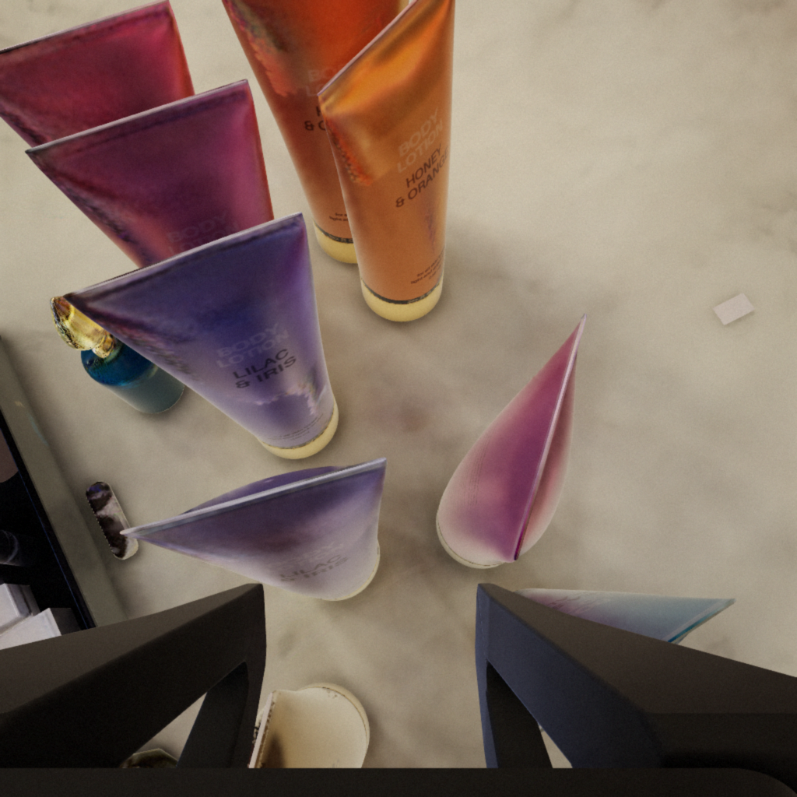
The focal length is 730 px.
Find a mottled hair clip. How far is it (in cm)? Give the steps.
Location: (105, 517)
Opposite edges: (94, 483), (129, 557)
Size in the image = √((129 - 94)² + (557 - 483)²) = 82 px
Real size ≈ 4.5 cm
Depth = focal length × real size / size in the image = 730 × 4.5 / 82 = 40.1 cm
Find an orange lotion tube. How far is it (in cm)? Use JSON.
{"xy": [384, 88], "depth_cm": 25.6}
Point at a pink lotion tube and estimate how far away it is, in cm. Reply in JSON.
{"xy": [482, 529], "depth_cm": 23.3}
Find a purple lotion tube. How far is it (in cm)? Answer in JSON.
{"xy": [267, 523], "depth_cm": 21.0}
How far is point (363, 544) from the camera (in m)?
0.268
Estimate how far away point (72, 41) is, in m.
0.247
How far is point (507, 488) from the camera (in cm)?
21.4
